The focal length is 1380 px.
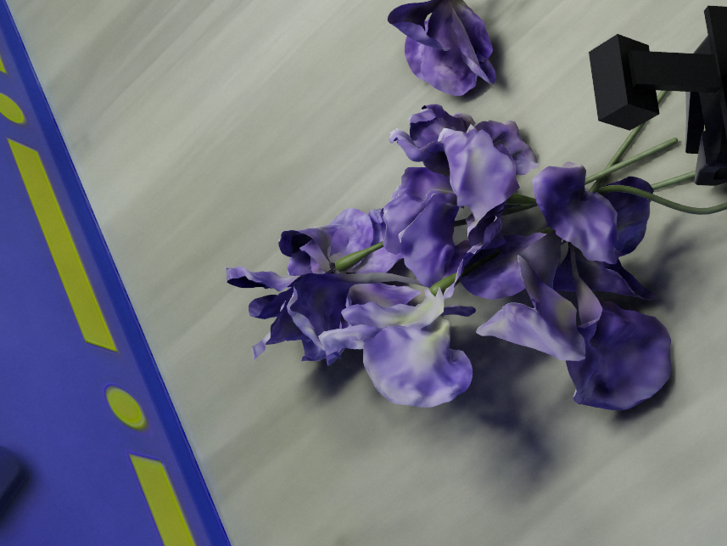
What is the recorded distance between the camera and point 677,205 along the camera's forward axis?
2.653ft

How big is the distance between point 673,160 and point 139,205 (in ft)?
1.526

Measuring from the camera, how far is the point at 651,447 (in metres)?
0.826

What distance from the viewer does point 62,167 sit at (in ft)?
3.881

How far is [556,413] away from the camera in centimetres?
86.8

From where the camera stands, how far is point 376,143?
3.317 feet

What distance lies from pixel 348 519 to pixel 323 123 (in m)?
0.302

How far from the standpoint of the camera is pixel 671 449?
0.818m

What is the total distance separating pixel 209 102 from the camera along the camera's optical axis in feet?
3.680

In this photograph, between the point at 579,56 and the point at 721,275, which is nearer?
the point at 721,275

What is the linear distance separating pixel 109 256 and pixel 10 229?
0.111 m

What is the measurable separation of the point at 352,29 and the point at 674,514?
0.454m

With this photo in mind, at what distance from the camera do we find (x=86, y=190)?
1177mm

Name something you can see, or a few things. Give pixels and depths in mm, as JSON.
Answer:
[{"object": "purple iris", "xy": [441, 141], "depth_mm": 852}]

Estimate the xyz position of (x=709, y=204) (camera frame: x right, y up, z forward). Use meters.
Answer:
(0.214, 0.042, 0.847)

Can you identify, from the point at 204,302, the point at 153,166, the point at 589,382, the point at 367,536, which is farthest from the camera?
the point at 153,166

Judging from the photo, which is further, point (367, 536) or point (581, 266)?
point (367, 536)

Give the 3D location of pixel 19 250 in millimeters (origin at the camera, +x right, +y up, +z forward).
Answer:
(-258, 17, 1037)
